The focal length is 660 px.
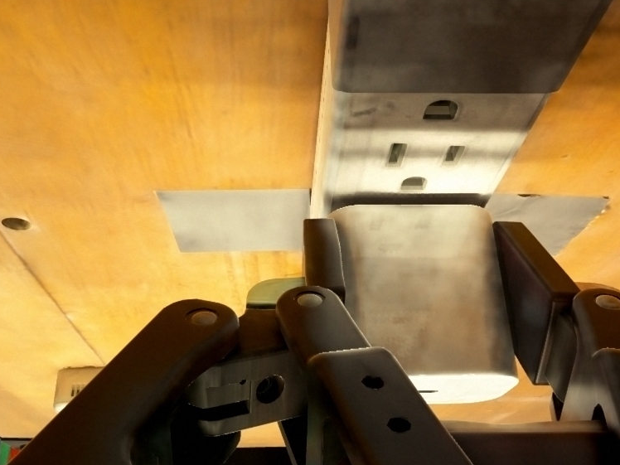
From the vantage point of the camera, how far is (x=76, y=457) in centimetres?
8.0

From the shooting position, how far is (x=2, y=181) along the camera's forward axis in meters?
0.202

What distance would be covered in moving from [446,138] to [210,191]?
0.308ft

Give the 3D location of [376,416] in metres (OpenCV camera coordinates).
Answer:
(0.008, 0.023, 0.083)

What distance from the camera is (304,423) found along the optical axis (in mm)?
121

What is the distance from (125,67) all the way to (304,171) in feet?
0.212

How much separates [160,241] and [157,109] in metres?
0.080

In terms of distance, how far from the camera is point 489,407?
0.542m

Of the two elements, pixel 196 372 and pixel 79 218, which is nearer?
pixel 196 372

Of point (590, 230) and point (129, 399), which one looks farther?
point (590, 230)

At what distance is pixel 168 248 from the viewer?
9.79 inches

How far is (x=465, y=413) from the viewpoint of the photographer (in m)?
0.562

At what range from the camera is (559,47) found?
0.377ft

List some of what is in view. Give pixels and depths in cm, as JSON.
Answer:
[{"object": "duct tape", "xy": [232, 222], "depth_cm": 23.1}]

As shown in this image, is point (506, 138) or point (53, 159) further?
point (53, 159)

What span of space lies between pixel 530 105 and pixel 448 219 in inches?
1.41

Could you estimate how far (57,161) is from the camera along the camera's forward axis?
0.193 meters

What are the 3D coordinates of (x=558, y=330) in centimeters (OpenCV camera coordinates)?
(4.8, 1.9, 12.8)
